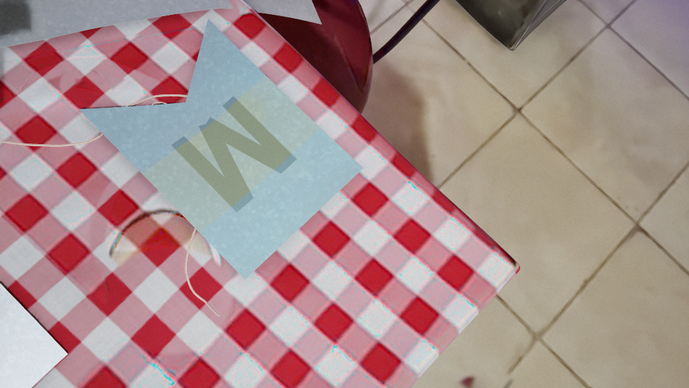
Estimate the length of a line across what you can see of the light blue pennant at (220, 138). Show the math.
Actual span ≈ 11.0 cm
Opposite edges: (163, 195), (275, 85)
Apparent span = √((275 − 163)² + (195 − 85)²) = 157 px
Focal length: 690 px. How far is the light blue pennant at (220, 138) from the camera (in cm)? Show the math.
Depth = focal length × actual span / apparent span = 690 × 11.0 / 157 = 48.3 cm
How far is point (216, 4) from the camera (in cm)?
49.6
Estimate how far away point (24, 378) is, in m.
0.395
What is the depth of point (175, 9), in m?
0.488
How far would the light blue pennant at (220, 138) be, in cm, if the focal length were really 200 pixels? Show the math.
Depth = focal length × actual span / apparent span = 200 × 11.0 / 157 = 14.0 cm
